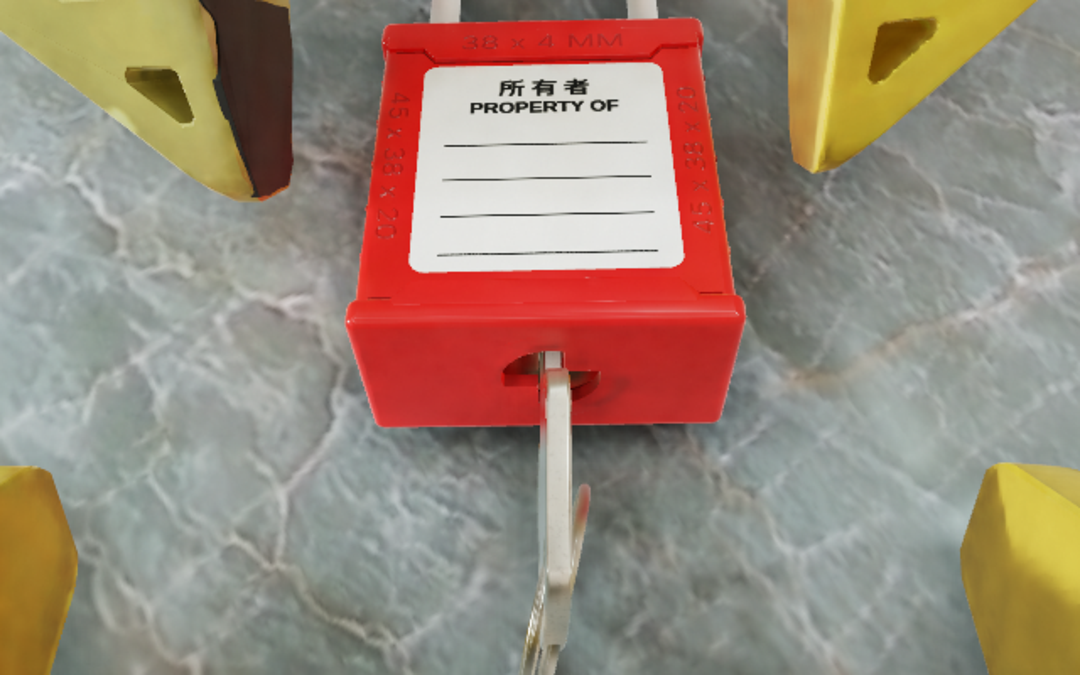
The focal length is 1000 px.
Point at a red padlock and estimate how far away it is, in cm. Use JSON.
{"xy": [471, 205], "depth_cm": 10.2}
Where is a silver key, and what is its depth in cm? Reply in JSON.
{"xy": [554, 459], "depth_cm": 8.4}
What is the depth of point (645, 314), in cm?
9.3
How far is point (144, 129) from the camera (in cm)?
9.6
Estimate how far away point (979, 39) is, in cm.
8.9
